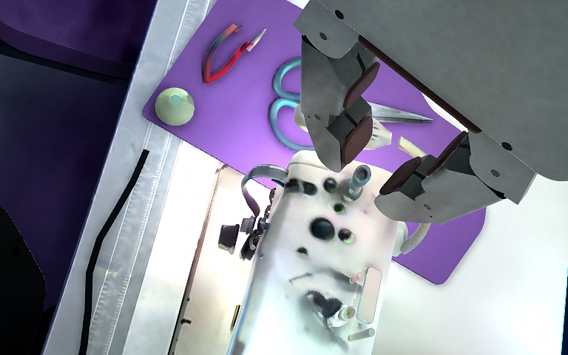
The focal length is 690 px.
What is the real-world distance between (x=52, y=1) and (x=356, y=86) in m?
0.826

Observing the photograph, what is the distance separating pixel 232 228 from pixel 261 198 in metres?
0.149

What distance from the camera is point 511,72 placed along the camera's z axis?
0.865 feet

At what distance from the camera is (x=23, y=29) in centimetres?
105.4

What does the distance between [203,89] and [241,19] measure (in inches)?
3.90

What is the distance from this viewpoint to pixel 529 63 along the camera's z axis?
0.830ft

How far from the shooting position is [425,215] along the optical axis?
0.418 metres

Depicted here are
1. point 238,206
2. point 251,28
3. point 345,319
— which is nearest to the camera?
point 345,319

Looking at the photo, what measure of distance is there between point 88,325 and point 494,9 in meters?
0.531

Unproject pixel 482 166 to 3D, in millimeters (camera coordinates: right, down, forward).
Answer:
(96, -6, 330)

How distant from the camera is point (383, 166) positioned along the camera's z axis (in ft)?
2.476

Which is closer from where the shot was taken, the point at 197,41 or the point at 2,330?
the point at 197,41

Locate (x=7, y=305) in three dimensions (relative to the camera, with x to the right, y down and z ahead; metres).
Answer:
(-0.447, 0.208, 1.109)

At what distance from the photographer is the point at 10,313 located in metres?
1.106

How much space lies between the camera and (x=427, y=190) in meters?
0.388

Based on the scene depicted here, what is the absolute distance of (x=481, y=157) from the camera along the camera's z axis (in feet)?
1.067

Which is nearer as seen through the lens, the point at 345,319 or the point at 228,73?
the point at 345,319

